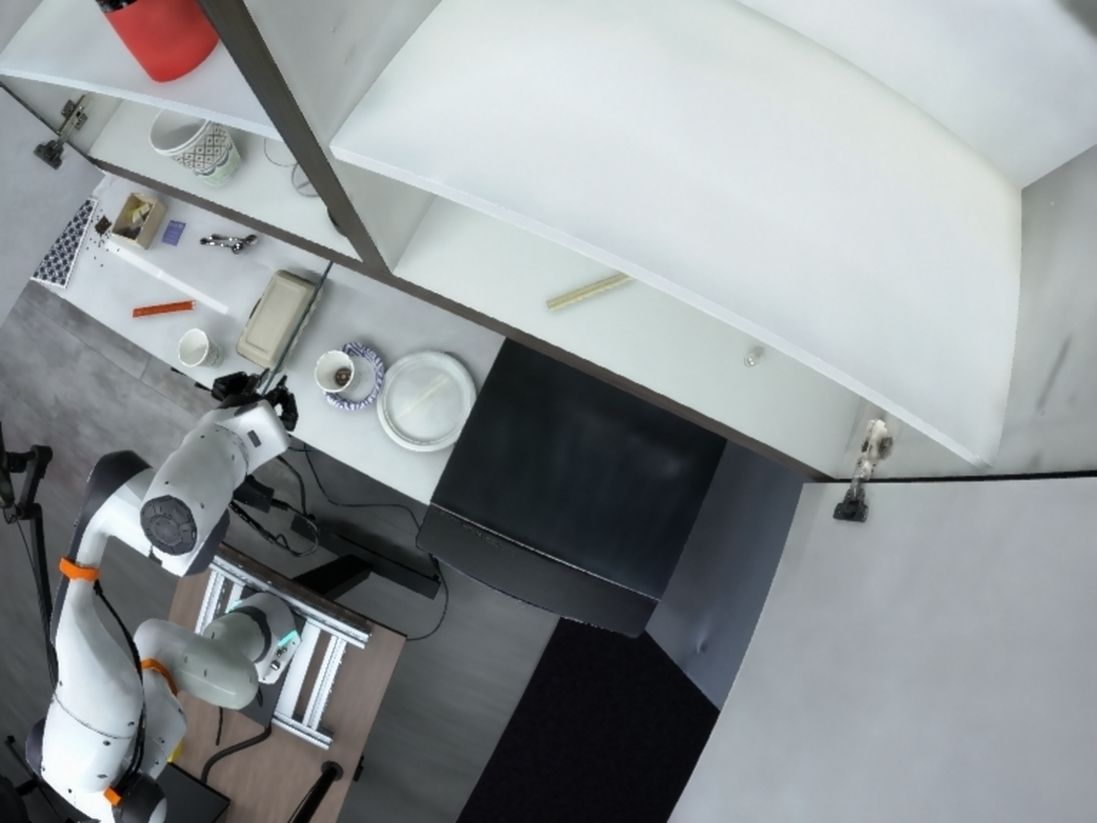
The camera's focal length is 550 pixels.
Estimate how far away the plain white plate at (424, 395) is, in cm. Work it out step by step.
Actual size ≈ 22.8 cm
Opposite edges: (402, 446), (445, 354)
Size in pixels = sqrt((445 - 402)^2 + (446 - 354)^2) = 102 px
Depth = focal length * actual size / size in pixels = 550 * 22.8 / 102 = 122.9 cm
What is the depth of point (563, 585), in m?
0.76
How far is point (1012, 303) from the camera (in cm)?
35.8
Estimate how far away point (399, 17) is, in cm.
31.8
